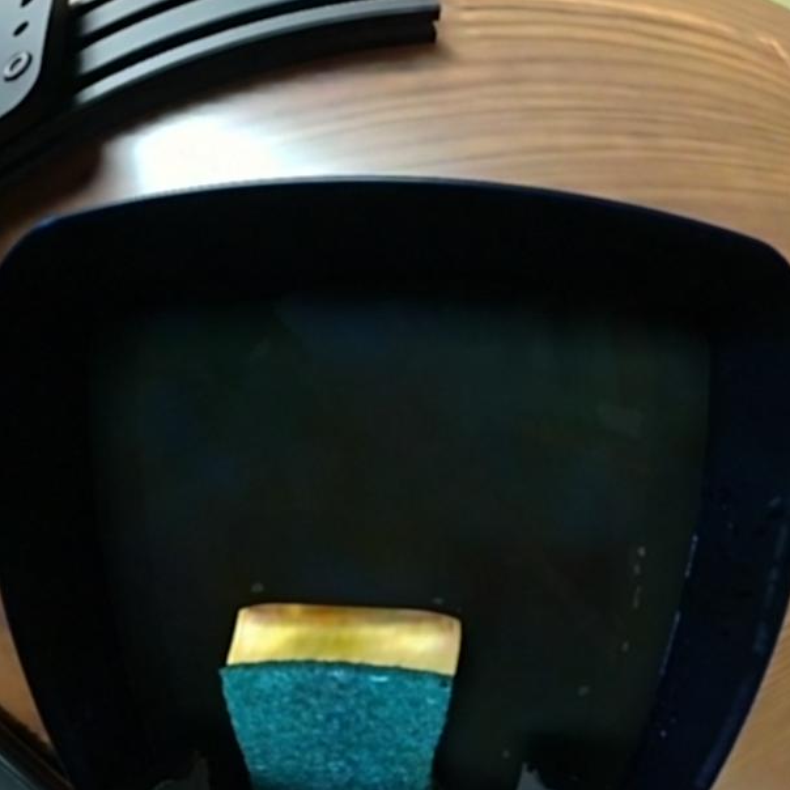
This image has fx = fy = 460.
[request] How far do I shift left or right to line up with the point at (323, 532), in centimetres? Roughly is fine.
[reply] 1 centimeter left
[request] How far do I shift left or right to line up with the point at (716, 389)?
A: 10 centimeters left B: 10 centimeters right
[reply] B: 10 centimeters right
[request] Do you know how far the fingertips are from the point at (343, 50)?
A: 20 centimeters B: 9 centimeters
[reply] A: 20 centimeters
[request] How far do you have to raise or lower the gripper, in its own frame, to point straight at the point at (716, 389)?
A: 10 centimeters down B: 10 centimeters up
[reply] B: 10 centimeters up
